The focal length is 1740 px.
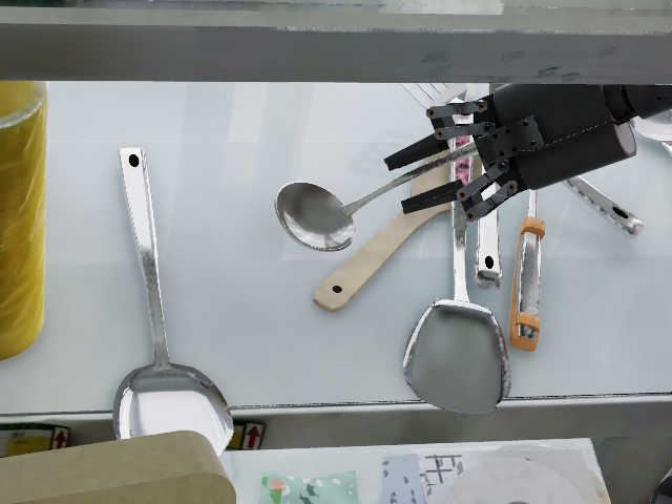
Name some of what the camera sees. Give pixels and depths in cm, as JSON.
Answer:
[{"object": "steel slotted turner", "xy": [489, 232], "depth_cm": 159.0}, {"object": "plain steel ladle", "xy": [324, 222], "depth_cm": 154.8}, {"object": "light wooden spatula", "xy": [337, 288], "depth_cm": 154.8}, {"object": "steel wok spatula", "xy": [444, 353], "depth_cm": 150.5}]

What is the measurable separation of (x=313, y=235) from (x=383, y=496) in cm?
54.7

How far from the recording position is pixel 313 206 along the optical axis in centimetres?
155.0

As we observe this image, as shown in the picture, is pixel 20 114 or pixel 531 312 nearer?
pixel 20 114

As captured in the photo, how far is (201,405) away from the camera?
1.431 m

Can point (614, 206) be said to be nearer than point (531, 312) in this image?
No

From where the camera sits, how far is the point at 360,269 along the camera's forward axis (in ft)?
5.145

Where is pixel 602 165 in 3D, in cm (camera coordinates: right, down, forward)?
(22.4, -7.3, 146.5)

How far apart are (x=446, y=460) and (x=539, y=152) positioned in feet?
2.138

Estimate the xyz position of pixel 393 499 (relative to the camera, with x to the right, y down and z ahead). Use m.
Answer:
(0.066, 0.283, 1.991)

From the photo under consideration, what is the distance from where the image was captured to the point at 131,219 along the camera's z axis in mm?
1545

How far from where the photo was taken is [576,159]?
1.463 metres

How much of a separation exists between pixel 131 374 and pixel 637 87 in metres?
0.480

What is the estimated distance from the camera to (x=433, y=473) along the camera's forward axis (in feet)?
6.636

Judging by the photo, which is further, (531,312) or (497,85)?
(497,85)

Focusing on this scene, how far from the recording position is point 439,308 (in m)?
1.528

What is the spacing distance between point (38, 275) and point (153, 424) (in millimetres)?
153

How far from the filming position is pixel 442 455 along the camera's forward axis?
204.3cm
